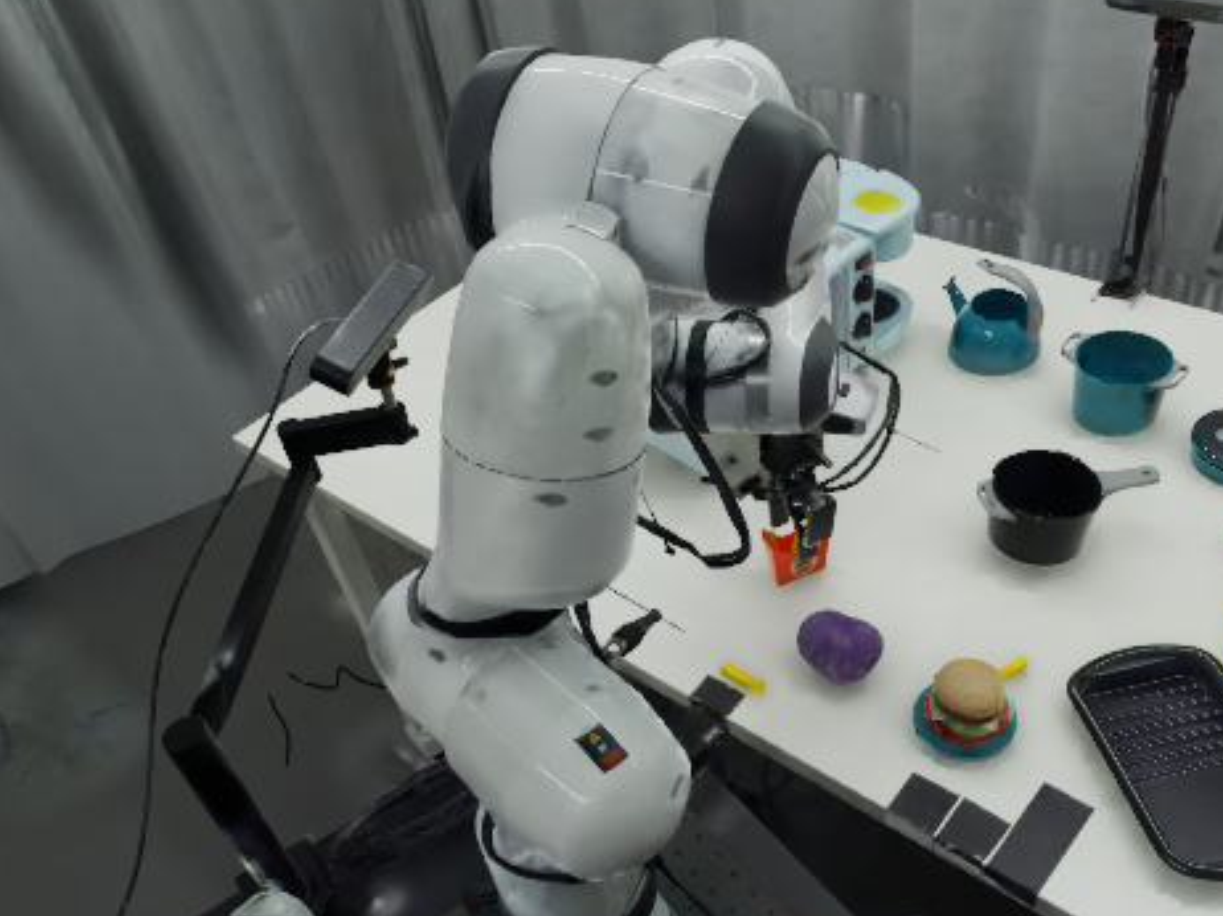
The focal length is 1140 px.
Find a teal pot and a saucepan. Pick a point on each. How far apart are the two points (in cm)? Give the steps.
Teal pot: at (1139, 374), depth ≈ 142.6 cm
Saucepan: at (1031, 485), depth ≈ 129.7 cm
Offset across the image ≈ 23.1 cm
Depth offset = 142.6 − 129.7 = 12.9 cm
Straight-line distance = √(offset across the image² + depth offset²) = √(23.1² + 12.9²) = 26.5 cm
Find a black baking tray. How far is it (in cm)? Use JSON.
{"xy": [1200, 798], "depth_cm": 103.0}
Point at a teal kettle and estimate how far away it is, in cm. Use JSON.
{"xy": [999, 316], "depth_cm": 156.2}
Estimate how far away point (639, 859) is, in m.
0.642
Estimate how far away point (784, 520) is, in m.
1.257
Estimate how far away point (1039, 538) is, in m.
1.209
